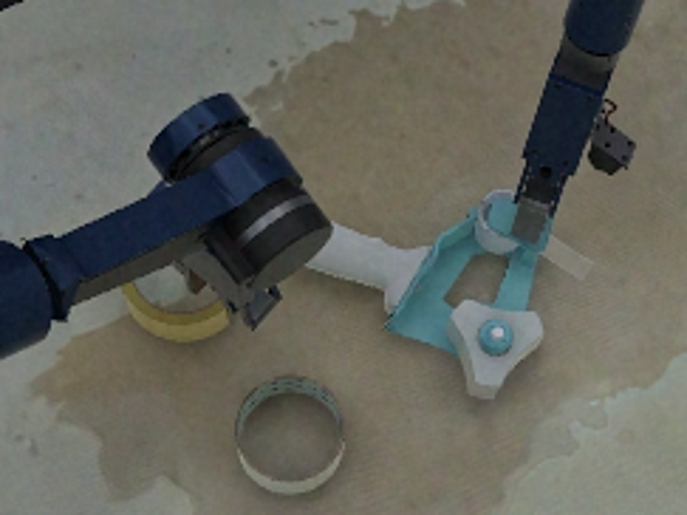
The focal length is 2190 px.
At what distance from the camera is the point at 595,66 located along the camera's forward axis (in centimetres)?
147.1

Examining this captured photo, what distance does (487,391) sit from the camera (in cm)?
163.8

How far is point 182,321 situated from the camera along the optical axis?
5.359ft

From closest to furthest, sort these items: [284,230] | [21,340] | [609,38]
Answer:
[21,340] → [284,230] → [609,38]

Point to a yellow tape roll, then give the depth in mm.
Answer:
(173,323), 1633 mm

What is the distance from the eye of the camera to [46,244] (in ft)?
3.868

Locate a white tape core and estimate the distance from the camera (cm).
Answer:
(250,468), 161.3 cm

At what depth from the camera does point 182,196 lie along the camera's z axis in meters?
1.244

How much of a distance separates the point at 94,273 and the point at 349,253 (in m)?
0.476

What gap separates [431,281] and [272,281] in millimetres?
409

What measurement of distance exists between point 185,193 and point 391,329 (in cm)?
45.6

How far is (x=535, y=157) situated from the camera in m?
1.520

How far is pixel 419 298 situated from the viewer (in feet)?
5.519

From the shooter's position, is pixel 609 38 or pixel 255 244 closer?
pixel 255 244

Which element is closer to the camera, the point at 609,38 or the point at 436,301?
the point at 609,38

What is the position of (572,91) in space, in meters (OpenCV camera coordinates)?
(0.154, -0.111, 1.466)

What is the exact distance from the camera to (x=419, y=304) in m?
1.681

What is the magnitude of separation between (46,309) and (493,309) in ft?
1.796

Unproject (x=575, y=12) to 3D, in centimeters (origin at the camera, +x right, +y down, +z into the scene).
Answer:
(15.4, -16.3, 144.8)
